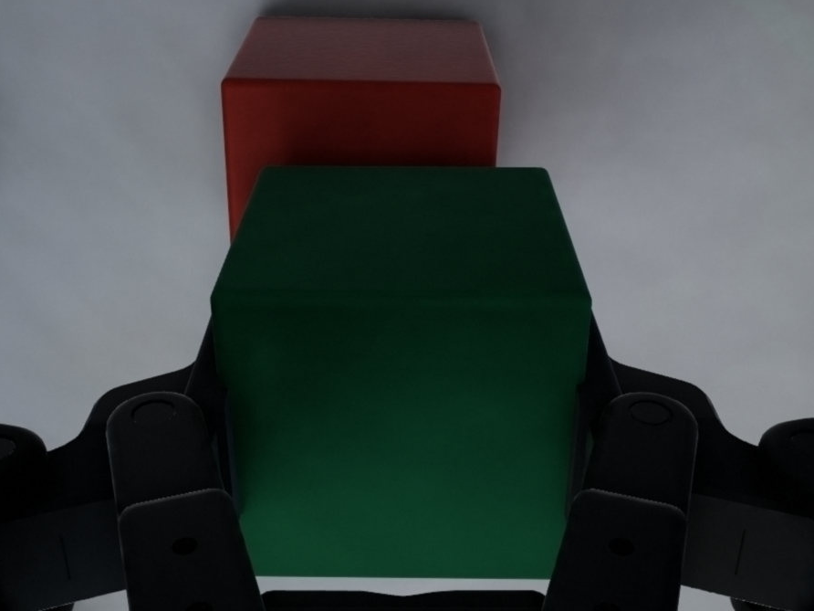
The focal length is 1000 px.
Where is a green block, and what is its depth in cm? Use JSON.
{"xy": [453, 283], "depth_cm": 13.2}
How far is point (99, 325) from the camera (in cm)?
25.5
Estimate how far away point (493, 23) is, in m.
0.220
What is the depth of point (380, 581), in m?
0.295
